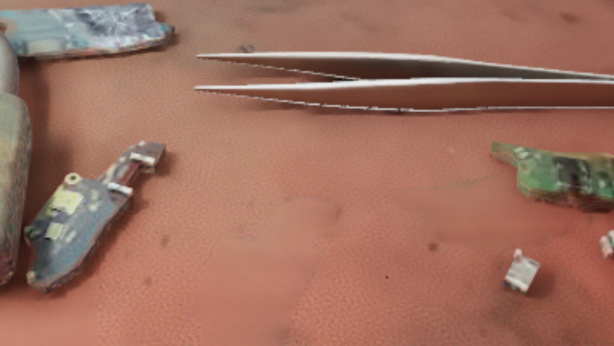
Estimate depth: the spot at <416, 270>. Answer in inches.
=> 7.1 inches
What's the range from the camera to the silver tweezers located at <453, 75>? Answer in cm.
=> 21.1 centimetres
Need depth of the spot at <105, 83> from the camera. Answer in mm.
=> 207 millimetres
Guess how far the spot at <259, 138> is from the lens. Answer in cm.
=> 20.0 centimetres
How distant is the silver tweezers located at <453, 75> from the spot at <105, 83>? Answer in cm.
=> 8.3 centimetres
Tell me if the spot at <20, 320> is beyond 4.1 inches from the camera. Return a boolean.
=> true
